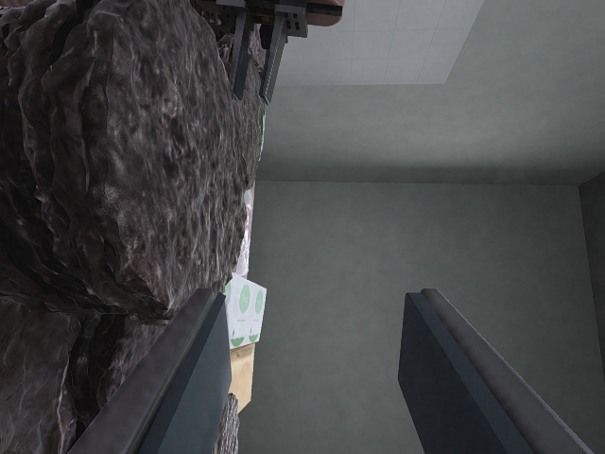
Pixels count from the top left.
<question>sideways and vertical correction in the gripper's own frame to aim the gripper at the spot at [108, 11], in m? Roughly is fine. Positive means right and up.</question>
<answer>(-0.08, 0.09)</answer>
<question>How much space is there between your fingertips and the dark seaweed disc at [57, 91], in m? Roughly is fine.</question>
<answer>0.13</answer>
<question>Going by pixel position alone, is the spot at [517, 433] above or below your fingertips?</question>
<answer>below</answer>
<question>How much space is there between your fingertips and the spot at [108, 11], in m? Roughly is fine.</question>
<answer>0.16</answer>
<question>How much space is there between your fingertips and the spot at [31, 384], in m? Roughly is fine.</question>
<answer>0.35</answer>
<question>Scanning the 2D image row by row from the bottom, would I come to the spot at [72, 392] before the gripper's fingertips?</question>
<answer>yes</answer>
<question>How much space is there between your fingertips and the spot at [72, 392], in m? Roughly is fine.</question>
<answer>0.39</answer>
